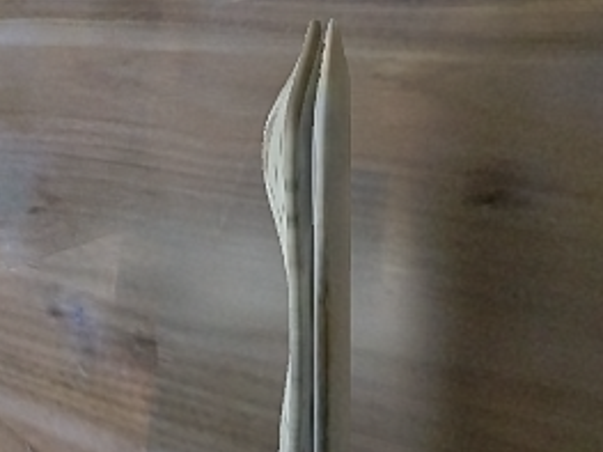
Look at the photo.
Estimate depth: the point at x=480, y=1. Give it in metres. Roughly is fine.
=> roughly 0.24 meters
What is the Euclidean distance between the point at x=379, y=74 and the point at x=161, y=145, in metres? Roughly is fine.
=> roughly 0.11 meters
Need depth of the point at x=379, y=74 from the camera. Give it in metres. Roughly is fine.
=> roughly 0.26 meters
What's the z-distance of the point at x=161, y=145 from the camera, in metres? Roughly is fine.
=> roughly 0.32 meters
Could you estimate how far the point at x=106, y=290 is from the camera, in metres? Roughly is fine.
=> roughly 0.35 meters
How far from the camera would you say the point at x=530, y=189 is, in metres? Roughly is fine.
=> roughly 0.24 meters
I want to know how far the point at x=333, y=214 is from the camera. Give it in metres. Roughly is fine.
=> roughly 0.16 meters
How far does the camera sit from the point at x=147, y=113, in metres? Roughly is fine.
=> roughly 0.33 meters
